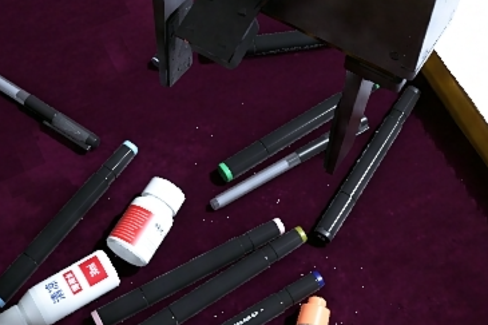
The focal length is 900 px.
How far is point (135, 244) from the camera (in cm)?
62.2
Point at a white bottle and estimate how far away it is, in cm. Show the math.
Location: (63, 301)
Endpoints: (22, 316), (112, 265)
Size in pixels = √((112 − 22)² + (316 − 265)²) = 103 px
Physical size ≈ 6.7 cm
Depth = focal length × physical size ÷ size in pixels = 900 × 6.7 ÷ 103 = 58.5 cm
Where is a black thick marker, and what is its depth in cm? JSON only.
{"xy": [326, 233], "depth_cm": 65.8}
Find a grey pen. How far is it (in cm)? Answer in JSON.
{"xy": [233, 193], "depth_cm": 67.0}
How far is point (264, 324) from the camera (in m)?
0.638
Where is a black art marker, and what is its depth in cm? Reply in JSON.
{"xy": [103, 179], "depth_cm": 66.0}
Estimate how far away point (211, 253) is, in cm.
64.3
